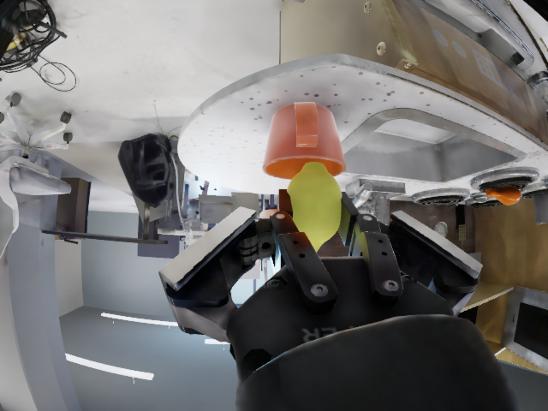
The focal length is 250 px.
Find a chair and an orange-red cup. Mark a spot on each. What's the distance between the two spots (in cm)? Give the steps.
Chair: pixel (38, 176), depth: about 81.9 cm
Orange-red cup: pixel (286, 145), depth: about 14.5 cm
Difference across the image: about 118.8 cm
Depth difference = 81.9 - 14.5 = 67.4 cm
Total distance = sqrt(difference across the image^2 + depth difference^2) = sqrt(118.8^2 + 67.4^2) = 136.6 cm
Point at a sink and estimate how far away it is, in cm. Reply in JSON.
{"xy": [443, 160], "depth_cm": 33.5}
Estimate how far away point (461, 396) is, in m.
0.022
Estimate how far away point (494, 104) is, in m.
0.135
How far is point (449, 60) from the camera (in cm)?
12.9
